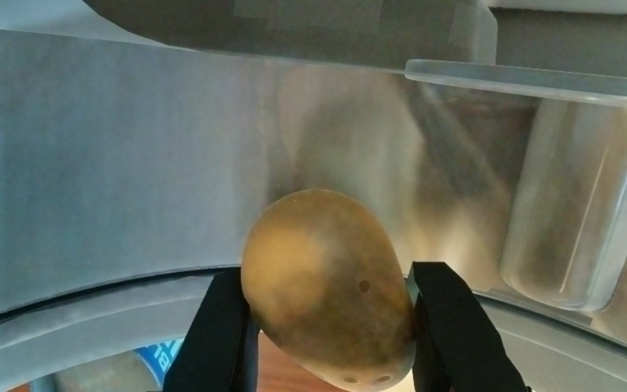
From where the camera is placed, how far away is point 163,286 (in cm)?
15.0

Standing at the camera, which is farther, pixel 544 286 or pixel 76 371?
pixel 76 371

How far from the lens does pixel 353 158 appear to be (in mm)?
155

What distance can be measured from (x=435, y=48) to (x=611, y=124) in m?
0.060

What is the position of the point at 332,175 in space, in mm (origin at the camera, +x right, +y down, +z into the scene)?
(7, -7, 157)

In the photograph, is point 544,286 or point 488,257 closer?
point 544,286

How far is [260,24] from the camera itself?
62 millimetres

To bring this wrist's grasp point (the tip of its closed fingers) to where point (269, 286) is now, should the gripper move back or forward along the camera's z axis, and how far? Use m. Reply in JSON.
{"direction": "back", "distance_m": 0.029}

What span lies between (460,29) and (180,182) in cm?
9.5

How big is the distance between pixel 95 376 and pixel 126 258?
0.118 meters

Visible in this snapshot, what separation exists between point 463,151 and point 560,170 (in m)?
0.037

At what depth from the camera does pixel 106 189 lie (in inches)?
5.11

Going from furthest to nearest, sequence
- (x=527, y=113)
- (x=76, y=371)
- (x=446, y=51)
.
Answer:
(x=76, y=371) > (x=527, y=113) > (x=446, y=51)

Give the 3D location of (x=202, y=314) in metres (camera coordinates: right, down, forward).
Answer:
(-0.027, 0.029, 0.112)

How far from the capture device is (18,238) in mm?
117

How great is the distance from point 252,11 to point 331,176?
0.322 ft

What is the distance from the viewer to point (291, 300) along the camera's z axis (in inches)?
4.16

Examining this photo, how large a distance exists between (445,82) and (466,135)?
12.3 centimetres

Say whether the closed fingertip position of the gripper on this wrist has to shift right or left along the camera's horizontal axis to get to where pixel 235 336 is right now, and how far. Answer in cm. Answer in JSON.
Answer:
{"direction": "left", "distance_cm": 2.4}

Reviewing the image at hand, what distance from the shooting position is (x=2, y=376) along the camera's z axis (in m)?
0.143

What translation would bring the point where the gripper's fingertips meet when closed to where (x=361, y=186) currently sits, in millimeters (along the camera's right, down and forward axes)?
(11, -30, 23)

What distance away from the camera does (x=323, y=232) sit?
0.104 metres

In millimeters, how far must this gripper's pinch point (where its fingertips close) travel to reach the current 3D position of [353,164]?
44

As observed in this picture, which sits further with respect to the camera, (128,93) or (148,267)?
(148,267)

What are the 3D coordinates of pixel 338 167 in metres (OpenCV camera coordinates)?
(0.008, -0.010, 0.156)

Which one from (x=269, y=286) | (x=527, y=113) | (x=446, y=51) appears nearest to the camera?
(x=446, y=51)

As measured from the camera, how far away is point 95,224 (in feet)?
0.429
